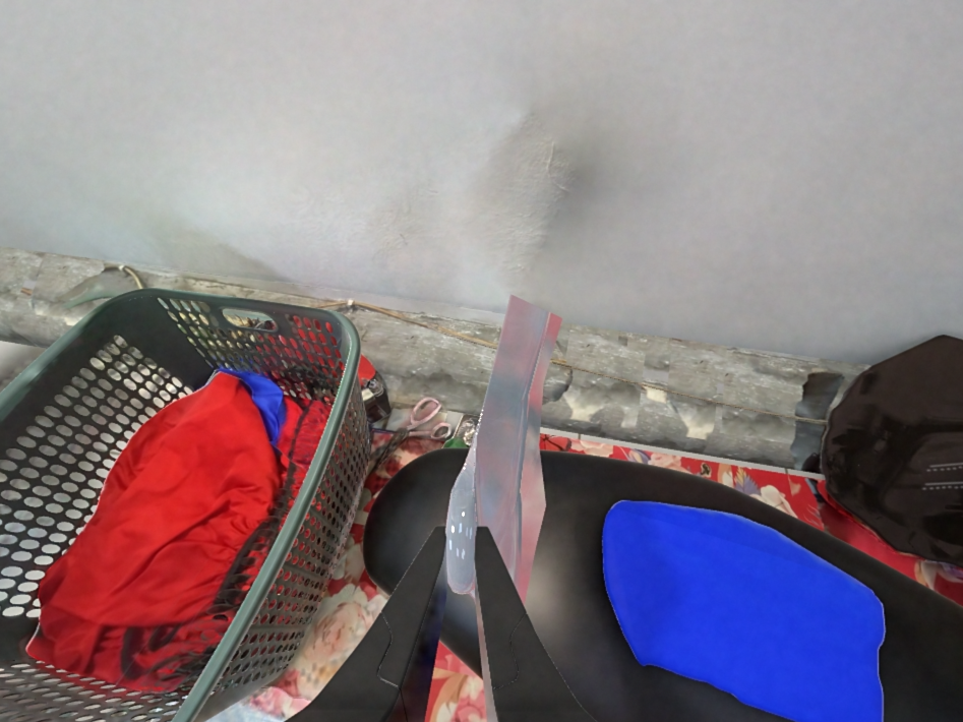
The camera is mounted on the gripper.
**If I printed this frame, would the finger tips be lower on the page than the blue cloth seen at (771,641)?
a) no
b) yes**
a

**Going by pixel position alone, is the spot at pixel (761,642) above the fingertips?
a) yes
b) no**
b

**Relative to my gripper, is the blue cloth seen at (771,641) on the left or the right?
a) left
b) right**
b

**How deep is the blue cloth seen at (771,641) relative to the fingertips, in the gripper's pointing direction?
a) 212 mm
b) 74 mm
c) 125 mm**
c

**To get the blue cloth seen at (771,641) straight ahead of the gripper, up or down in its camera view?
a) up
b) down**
b

